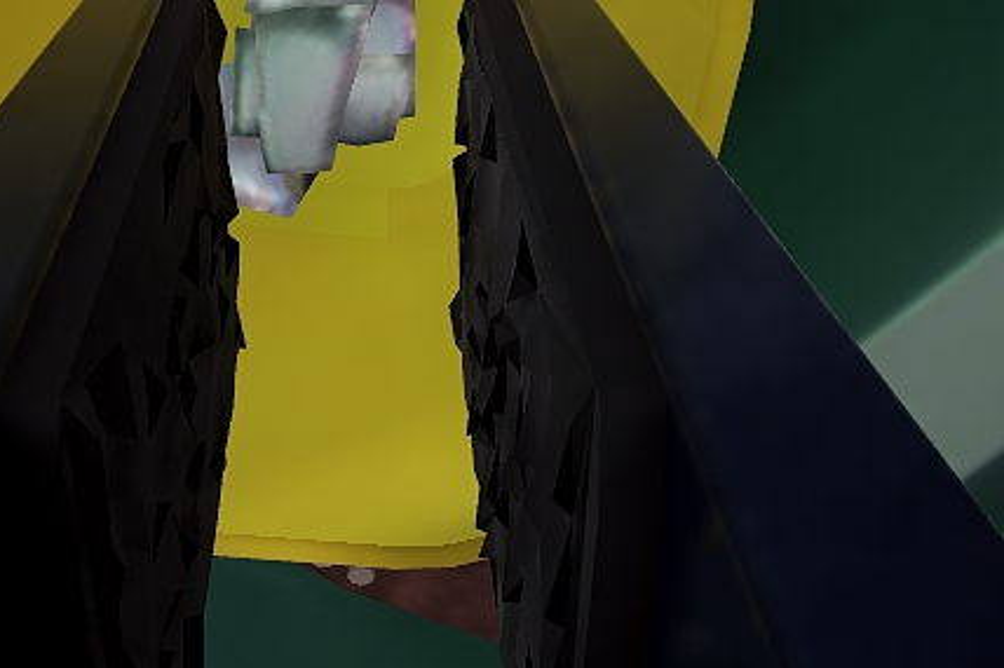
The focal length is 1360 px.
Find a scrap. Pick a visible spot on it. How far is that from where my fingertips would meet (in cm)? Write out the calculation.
Where the fingertips would meet: pixel (345, 171), depth: about 8.8 cm
Scrap: pixel (306, 99), depth: about 12.6 cm
Ahead = object depth - fingertip depth = 12.6 - 8.8 = 3.8 cm
Right of the fingertips: about -0.5 cm
Down from the fingertips: about -1.4 cm
Distance = sqrt(ahead^2 + right^2 + down^2) = sqrt(3.8^2 + (-0.5)^2 + (-1.4)^2) = 4.1 cm
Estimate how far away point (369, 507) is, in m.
0.11
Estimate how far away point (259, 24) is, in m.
0.12
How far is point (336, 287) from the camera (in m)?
0.13
